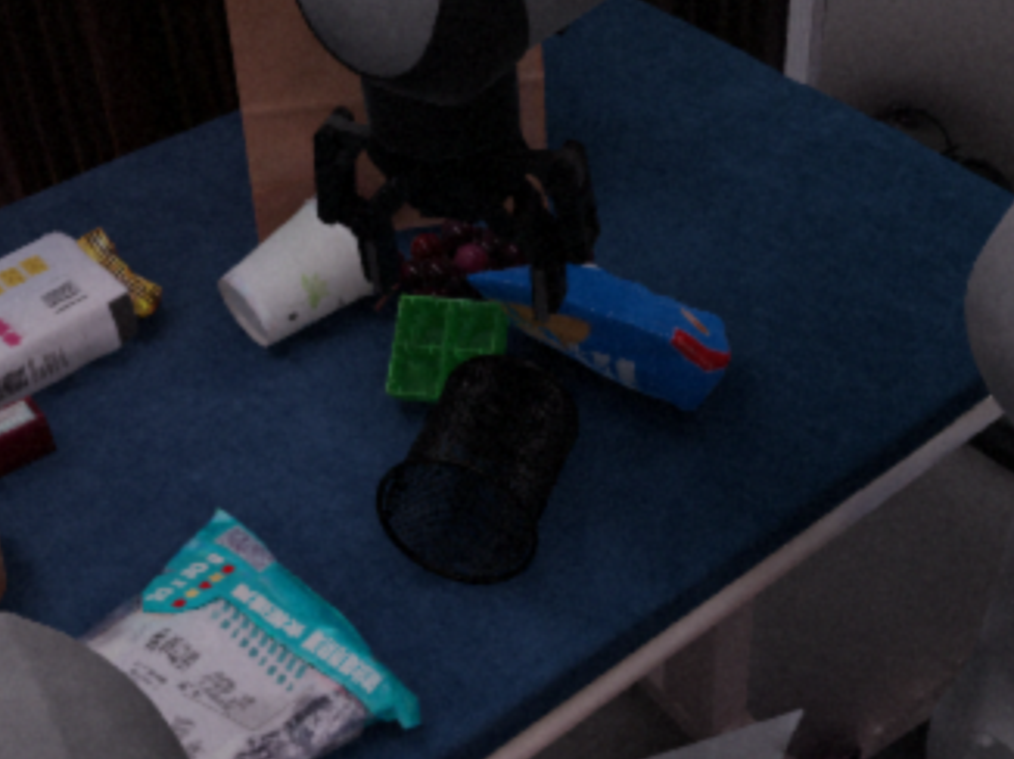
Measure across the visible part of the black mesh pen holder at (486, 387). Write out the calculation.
True size ≈ 7.7 cm
Edges: (423, 429), (544, 507)
Size in the image = sqrt((544 - 423)^2 + (507 - 429)^2) = 144 px
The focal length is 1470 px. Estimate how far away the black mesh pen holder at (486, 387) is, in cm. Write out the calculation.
Distance = focal length * true size / size in the image = 1470 * 7.7 / 144 = 78.6 cm
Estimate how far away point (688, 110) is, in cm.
117.6
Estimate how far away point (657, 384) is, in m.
0.887
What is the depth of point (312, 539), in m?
0.836
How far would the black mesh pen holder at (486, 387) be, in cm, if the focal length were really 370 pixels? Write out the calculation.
Distance = focal length * true size / size in the image = 370 * 7.7 / 144 = 19.8 cm
